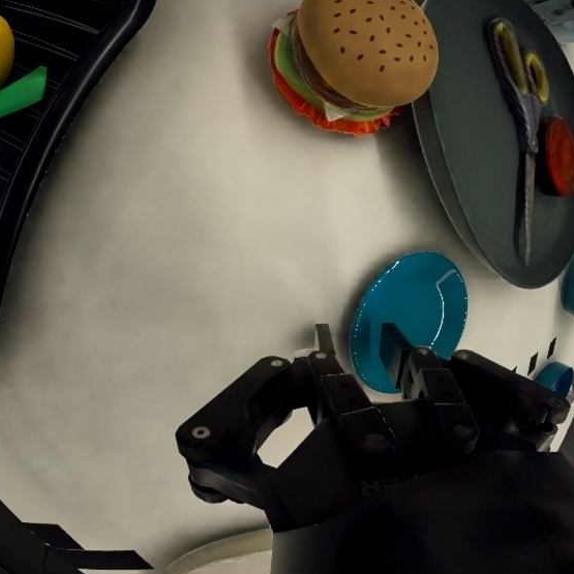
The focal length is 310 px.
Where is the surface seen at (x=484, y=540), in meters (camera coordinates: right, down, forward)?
(0.025, 0.032, 0.024)

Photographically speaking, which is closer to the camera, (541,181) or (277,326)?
(277,326)

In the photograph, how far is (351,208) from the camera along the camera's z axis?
16.2 cm

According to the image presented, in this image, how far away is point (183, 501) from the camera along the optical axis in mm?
186

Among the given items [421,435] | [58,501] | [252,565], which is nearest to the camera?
[421,435]

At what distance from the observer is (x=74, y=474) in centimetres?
15.6

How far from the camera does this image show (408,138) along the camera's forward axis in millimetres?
161

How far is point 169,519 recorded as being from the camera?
0.616ft

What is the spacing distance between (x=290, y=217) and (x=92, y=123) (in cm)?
11.4

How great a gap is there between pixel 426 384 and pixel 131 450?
182 mm

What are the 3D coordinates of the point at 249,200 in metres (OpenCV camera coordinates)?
(-0.018, -0.043, 0.147)

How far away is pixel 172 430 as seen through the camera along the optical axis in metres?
0.168

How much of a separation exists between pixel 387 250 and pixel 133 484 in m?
0.238

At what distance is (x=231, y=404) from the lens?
0.091m

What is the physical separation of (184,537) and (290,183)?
0.295m

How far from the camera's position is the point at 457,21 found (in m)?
0.141

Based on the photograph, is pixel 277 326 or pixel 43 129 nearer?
pixel 43 129
